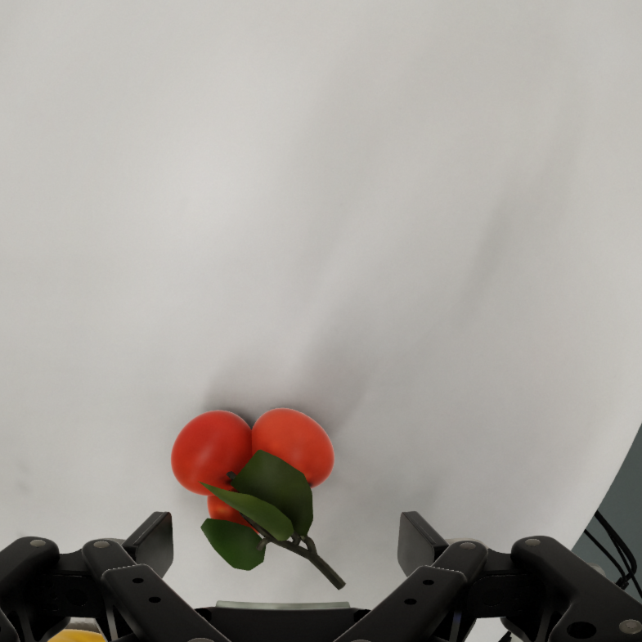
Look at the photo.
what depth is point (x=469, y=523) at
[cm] 24.2 centimetres
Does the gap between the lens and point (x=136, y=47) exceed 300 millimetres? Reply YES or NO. NO
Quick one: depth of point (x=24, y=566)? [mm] 66 millimetres
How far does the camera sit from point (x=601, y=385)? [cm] 23.7 centimetres
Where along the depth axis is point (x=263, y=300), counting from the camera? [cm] 20.2 centimetres
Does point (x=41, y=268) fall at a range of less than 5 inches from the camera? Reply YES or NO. NO
